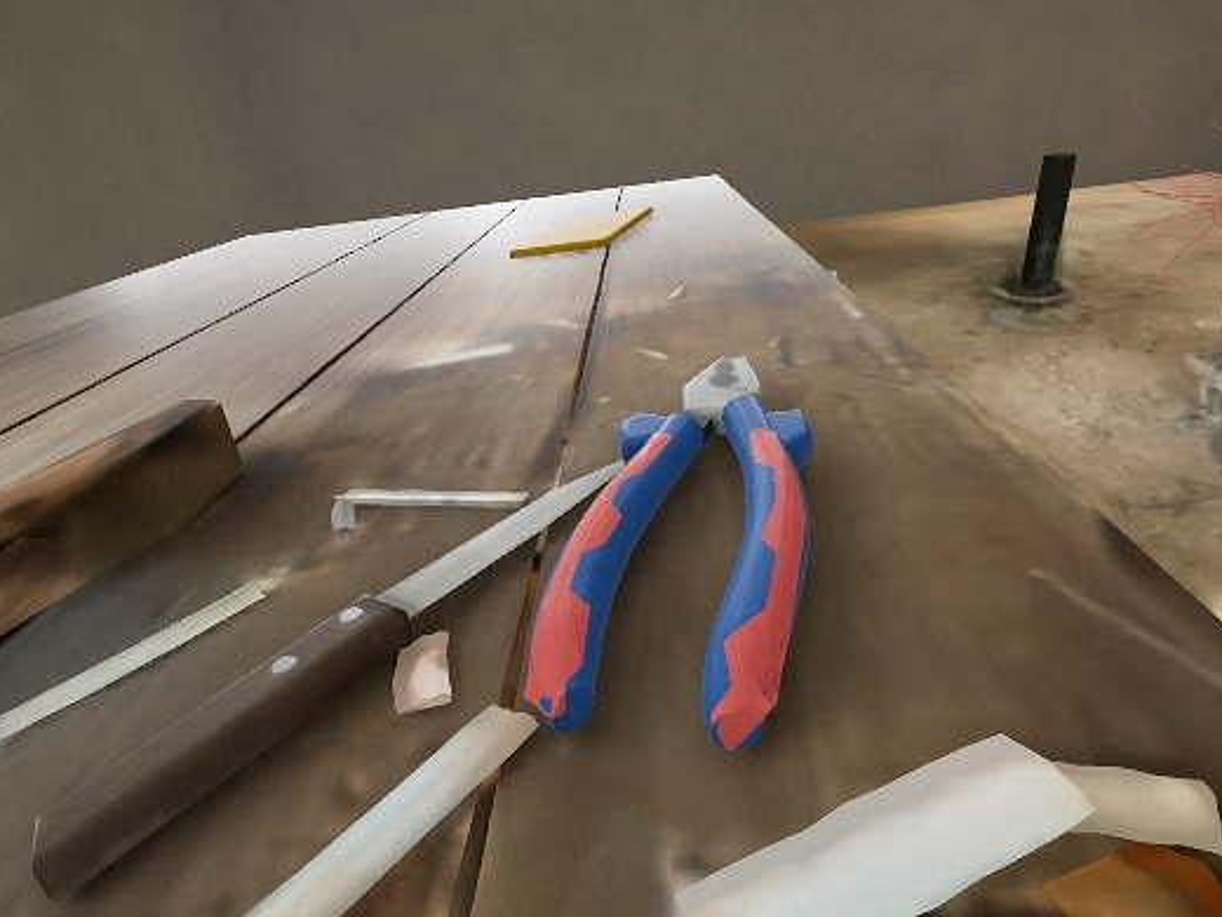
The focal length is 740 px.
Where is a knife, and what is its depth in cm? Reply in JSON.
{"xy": [135, 779], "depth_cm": 13.7}
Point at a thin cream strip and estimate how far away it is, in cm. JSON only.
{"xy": [15, 715], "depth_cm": 17.4}
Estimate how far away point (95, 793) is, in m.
0.135
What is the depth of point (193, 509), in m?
0.264
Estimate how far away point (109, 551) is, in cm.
23.5
